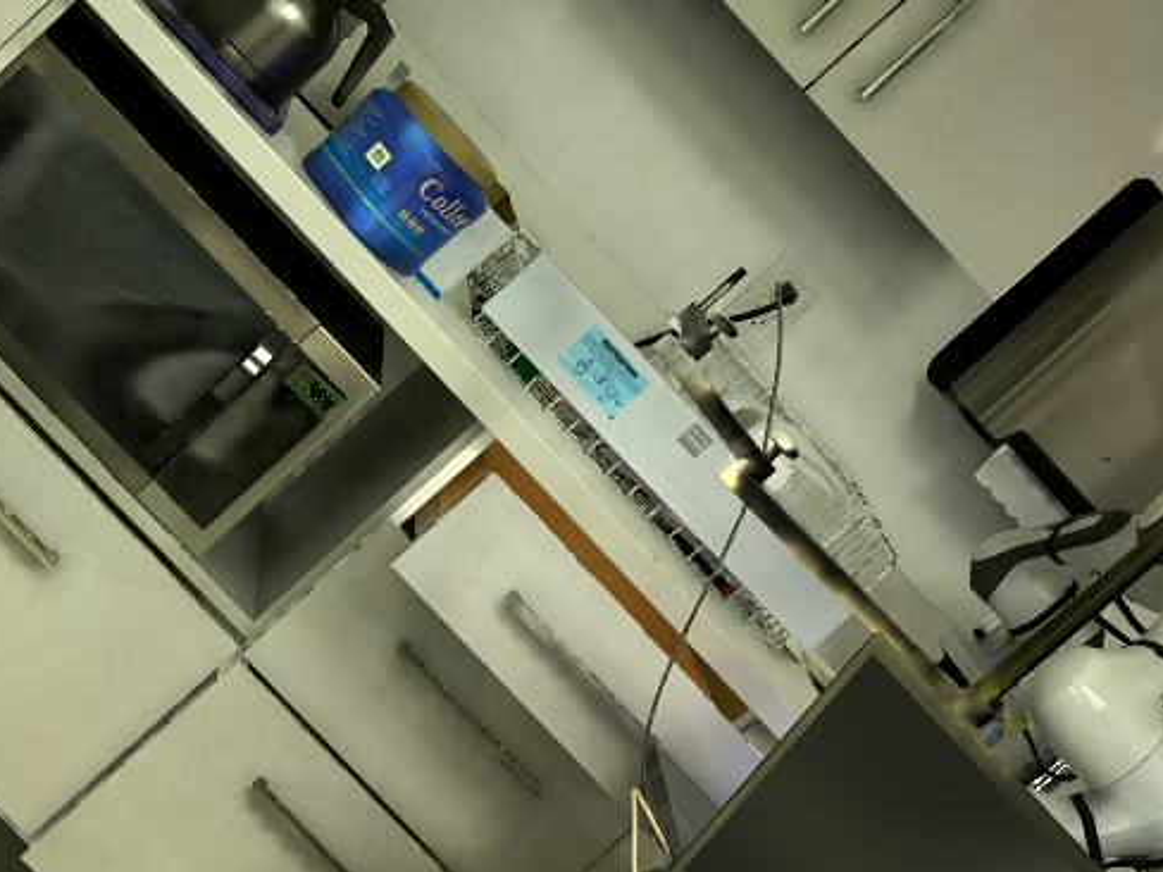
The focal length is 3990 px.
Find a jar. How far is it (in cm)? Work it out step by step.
Pixel: (389, 208)
Endpoints: (340, 126), (447, 242)
Span in pixels = √((447 − 340)² + (242 − 126)²) = 158 px
Real span ≈ 17.5 cm
Distance = focal length × real span ÷ span in pixels = 3990 × 17.5 ÷ 158 = 441.9 cm
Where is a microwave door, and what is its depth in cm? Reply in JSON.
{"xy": [27, 263], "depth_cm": 442.9}
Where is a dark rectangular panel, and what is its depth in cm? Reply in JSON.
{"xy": [949, 851], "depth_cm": 366.1}
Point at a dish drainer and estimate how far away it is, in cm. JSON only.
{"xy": [561, 329], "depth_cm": 458.8}
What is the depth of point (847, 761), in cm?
363.2
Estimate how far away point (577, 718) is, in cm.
432.4
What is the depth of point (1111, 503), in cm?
490.3
